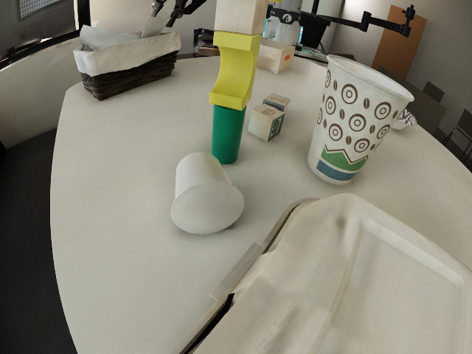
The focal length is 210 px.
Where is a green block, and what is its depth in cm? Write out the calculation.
Location: (230, 131)
Opposite edges: (211, 133), (241, 135)
Size in the image = sqrt((241 - 211)^2 + (135 - 133)^2) = 30 px
Physical size: about 2.7 cm
Depth = focal length * physical size / size in the image = 210 * 2.7 / 30 = 18.9 cm
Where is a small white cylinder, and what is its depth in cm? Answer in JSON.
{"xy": [205, 212], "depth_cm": 13.5}
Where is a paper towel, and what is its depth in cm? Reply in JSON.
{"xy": [158, 26], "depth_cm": 28.1}
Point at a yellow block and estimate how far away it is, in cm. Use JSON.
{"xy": [239, 77], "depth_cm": 15.9}
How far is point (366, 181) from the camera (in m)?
0.215
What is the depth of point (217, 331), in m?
0.052
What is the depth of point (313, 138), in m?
0.203
